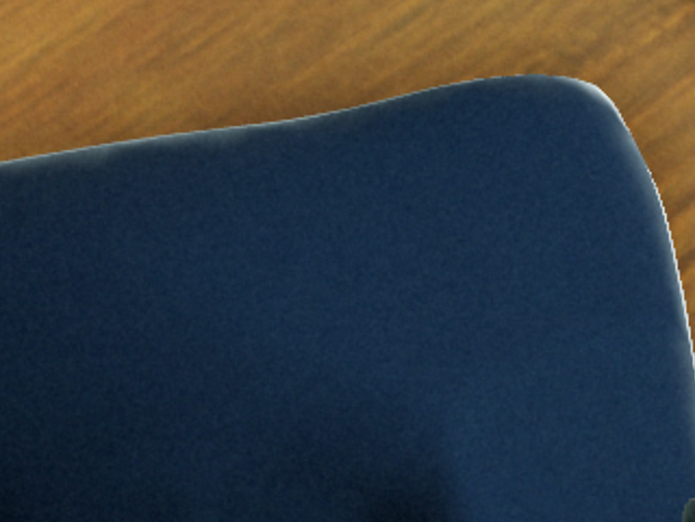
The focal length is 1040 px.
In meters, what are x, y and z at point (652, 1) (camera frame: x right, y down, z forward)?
(0.052, -0.044, 0.169)

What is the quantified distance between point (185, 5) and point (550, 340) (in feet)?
0.311

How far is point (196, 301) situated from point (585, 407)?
48mm

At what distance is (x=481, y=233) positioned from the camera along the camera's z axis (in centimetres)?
12.9

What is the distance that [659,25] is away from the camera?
168mm

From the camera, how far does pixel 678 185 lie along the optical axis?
0.161 meters

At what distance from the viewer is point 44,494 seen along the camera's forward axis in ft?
0.331

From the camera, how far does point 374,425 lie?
116 mm

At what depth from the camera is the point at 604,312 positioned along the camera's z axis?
0.129 m

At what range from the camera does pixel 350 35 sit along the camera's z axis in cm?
17.6

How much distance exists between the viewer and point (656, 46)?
0.167 m

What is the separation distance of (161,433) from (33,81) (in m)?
0.098

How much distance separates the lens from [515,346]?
125mm

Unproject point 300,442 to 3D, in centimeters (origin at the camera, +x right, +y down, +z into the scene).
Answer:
(-0.5, 1.9, 11.2)

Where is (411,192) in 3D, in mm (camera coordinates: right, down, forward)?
(8, -9, 130)
